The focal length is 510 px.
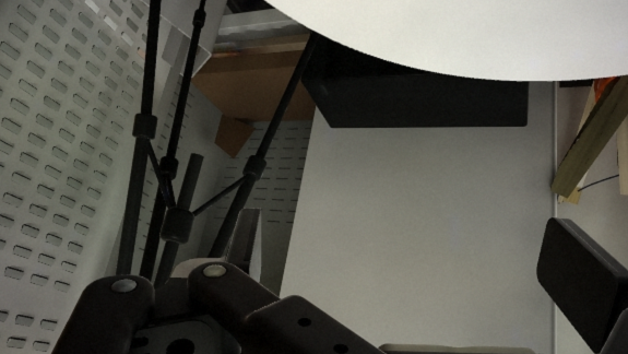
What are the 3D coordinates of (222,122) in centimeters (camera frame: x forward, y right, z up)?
(194.9, -35.0, 20.6)

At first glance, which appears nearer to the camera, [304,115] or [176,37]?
[176,37]

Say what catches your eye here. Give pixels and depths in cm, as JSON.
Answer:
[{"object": "slat", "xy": [611, 110], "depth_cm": 109.2}]

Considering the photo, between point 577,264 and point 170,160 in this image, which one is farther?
point 170,160

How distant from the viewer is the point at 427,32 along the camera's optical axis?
1.639ft

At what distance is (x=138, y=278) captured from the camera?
0.357 ft

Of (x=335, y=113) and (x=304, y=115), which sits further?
(x=304, y=115)

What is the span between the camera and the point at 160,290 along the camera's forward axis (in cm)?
11.5

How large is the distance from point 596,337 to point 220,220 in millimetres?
1782

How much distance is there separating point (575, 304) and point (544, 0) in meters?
0.370

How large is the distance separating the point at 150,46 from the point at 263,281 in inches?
41.94

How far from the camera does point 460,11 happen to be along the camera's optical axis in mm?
465

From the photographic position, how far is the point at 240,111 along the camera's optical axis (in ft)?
6.217

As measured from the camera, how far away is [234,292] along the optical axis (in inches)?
4.12

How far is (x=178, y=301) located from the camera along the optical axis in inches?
4.37

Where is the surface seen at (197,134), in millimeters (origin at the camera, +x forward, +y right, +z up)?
(1824, -417, 150)

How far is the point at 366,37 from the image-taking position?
0.523 meters

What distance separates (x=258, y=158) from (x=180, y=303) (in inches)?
30.64
